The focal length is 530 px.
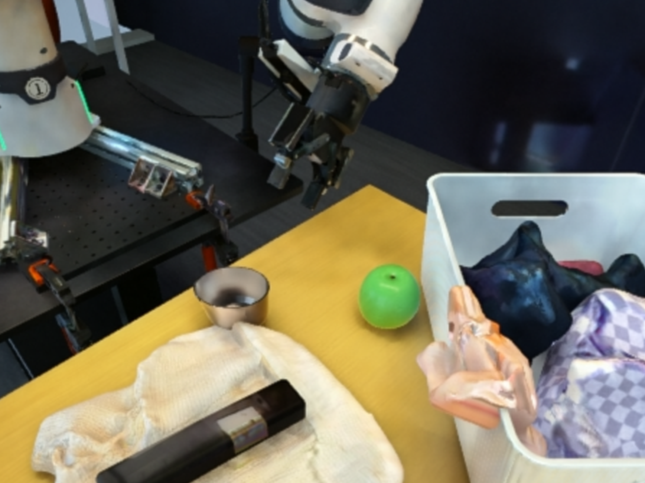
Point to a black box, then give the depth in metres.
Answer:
(235,434), 0.518 metres

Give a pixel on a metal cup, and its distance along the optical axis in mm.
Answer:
(247, 296), 708 mm

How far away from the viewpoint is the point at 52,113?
0.864 meters

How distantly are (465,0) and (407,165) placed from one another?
69.4 cm

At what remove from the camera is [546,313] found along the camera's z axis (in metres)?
0.502

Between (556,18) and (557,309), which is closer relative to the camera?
(557,309)

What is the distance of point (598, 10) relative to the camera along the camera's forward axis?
177.6 cm

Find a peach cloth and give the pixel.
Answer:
(466, 390)

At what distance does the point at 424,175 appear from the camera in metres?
2.353

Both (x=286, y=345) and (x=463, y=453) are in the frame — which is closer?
(x=463, y=453)

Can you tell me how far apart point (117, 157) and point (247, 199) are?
25.9 cm

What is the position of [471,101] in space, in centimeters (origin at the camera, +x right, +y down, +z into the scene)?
(61.5, -57.9, 224.2)

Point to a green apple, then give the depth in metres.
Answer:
[380,291], 0.648 metres

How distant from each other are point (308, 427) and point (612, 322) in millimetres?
329

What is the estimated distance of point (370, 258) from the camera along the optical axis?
0.792 metres

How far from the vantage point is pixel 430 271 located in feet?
2.217

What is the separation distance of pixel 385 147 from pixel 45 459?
2.207 m

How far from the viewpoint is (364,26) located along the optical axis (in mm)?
684

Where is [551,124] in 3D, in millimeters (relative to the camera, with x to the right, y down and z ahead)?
(869, -442, 2056)

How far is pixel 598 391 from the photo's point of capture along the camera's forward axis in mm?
470

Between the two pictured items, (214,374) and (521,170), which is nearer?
(214,374)
